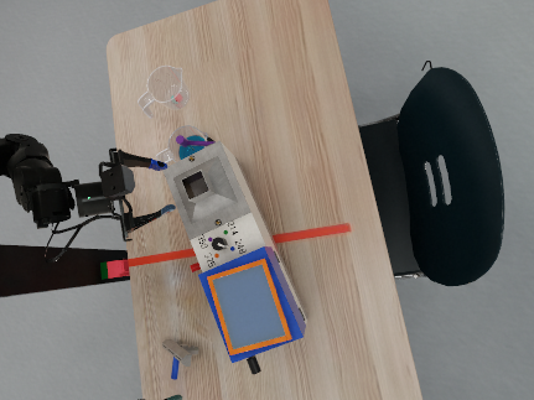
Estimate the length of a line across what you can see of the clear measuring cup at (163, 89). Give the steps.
Physical size ≈ 11.8 cm
Opposite edges: (140, 98), (185, 82)
Size in pixels = √((185 − 140)² + (98 − 82)²) = 48 px
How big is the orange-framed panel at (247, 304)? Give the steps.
Physical size ≈ 14.0 cm
Opposite edges: (236, 267), (261, 347)
Size in pixels = √((261 − 236)² + (347 − 267)²) = 84 px
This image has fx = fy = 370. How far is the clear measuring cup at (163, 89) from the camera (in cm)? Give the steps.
Distance = focal length × physical size ÷ size in pixels = 370 × 11.8 ÷ 48 = 91.0 cm
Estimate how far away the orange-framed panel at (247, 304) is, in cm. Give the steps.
Distance = focal length × physical size ÷ size in pixels = 370 × 14.0 ÷ 84 = 61.7 cm
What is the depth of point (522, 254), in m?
1.32
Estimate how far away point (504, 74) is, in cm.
140.9
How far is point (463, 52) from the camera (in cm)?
146.0
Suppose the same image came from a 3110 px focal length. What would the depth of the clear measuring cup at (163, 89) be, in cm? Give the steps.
Distance = focal length × physical size ÷ size in pixels = 3110 × 11.8 ÷ 48 = 764.5 cm
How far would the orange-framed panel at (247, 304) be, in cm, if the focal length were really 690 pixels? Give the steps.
Distance = focal length × physical size ÷ size in pixels = 690 × 14.0 ÷ 84 = 115.0 cm
